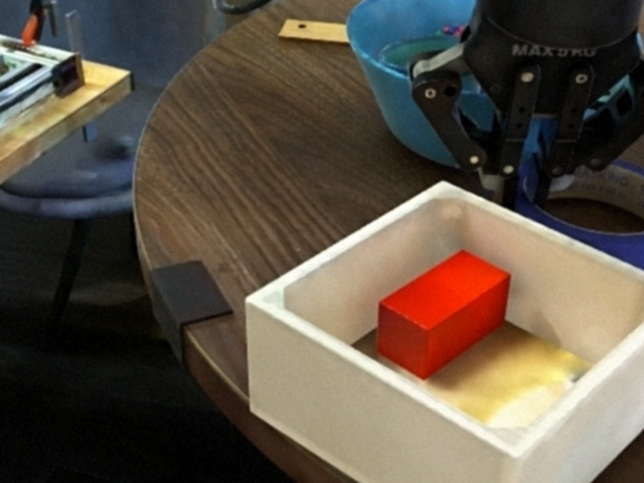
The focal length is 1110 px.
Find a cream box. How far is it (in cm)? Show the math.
Position in the image: (591, 364)
Endpoints: (320, 253), (620, 450)
Span in pixels = √((620 - 320)² + (450 - 253)²) = 359 px
True span ≈ 14.8 cm
Depth = focal length × true span / span in pixels = 1110 × 14.8 / 359 = 45.8 cm
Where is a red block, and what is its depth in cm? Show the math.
Position in the image: (447, 309)
Endpoints: (381, 355), (501, 270)
Span in pixels = √((501 - 381)² + (355 - 270)²) = 147 px
True span ≈ 6.8 cm
Depth = focal length × true span / span in pixels = 1110 × 6.8 / 147 = 51.3 cm
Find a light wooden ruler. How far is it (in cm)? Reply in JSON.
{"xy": [297, 35], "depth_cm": 79.8}
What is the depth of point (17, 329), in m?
2.20
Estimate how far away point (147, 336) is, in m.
2.19
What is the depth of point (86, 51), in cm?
211.1
